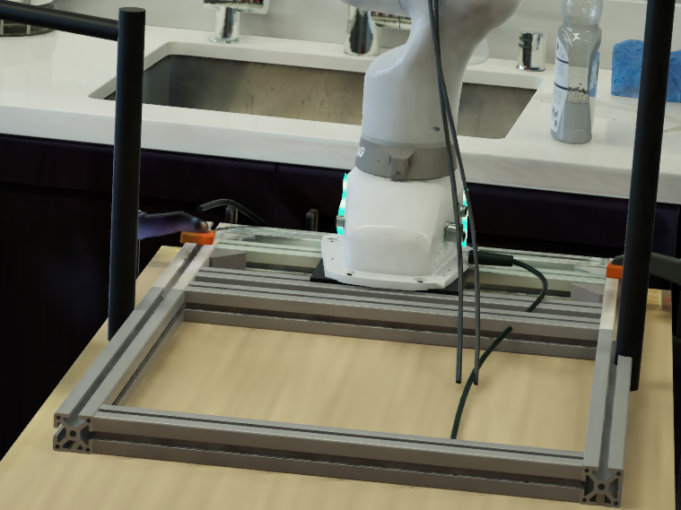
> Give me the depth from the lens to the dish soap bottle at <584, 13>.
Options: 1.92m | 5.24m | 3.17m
3.17m
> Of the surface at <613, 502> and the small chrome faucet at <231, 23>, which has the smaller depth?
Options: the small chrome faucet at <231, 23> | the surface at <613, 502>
the surface at <613, 502>
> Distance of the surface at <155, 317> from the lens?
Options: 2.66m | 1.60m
2.66m
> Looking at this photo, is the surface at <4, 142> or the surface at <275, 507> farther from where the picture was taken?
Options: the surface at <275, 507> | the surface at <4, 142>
the surface at <4, 142>
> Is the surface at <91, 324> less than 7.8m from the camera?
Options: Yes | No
Yes
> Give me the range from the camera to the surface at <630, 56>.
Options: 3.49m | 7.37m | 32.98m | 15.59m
3.49m
